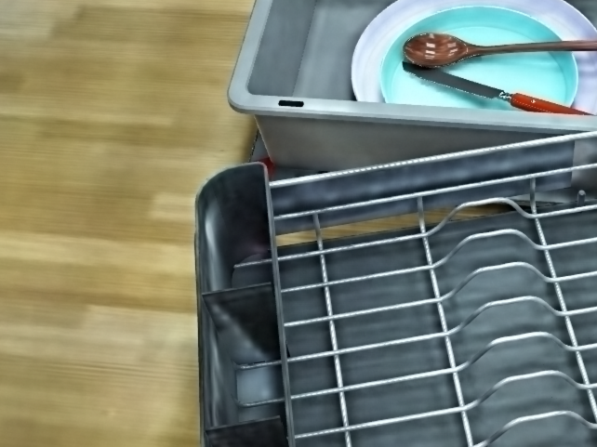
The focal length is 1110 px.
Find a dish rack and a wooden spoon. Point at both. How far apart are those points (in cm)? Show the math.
Dish rack: at (232, 233), depth ≈ 85.9 cm
Wooden spoon: at (425, 52), depth ≈ 107.9 cm
Offset in the image plane ≈ 21.9 cm
Depth offset = 107.9 - 85.9 = 22.0 cm
Straight-line distance = √(offset in the image plane² + depth offset²) = √(21.9² + 22.0²) = 31.0 cm
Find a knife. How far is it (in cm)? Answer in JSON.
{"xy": [524, 104], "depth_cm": 99.7}
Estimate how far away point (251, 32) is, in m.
0.96
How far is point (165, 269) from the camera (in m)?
0.94
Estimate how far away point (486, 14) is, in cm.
109.9
